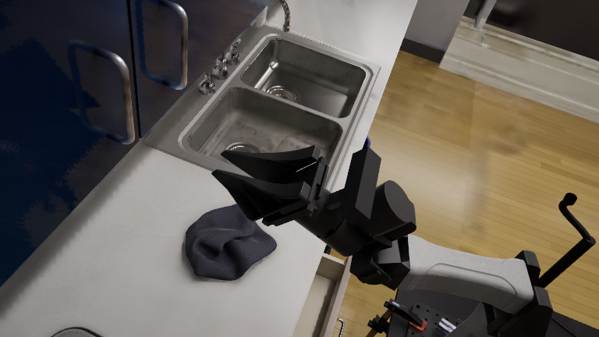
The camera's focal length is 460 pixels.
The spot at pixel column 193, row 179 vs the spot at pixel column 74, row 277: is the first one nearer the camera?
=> no
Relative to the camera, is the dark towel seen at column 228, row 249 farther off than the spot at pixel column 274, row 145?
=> no
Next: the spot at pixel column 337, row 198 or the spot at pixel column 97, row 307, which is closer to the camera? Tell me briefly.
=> Pretty sure it's the spot at pixel column 337, row 198.
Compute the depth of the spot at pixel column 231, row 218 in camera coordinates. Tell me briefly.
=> Depth: 1165 millimetres.
